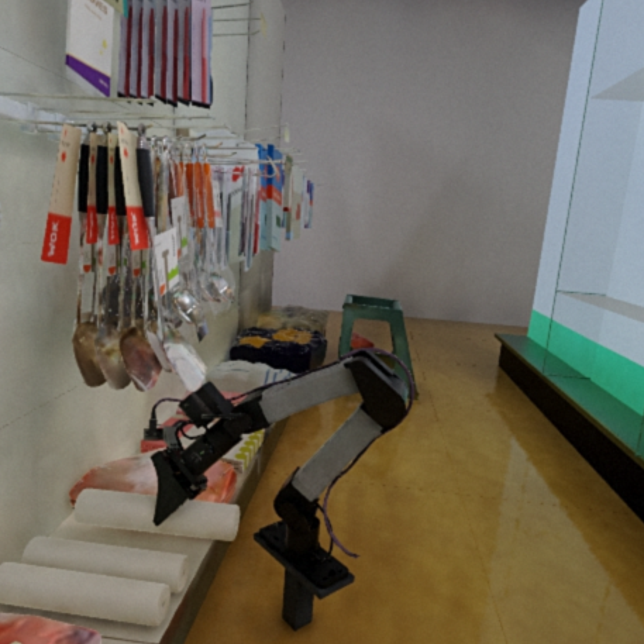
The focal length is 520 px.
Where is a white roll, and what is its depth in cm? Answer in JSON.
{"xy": [102, 503], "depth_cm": 92.6}
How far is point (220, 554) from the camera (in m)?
1.16
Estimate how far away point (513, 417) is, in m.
2.25
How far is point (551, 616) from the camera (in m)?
1.08
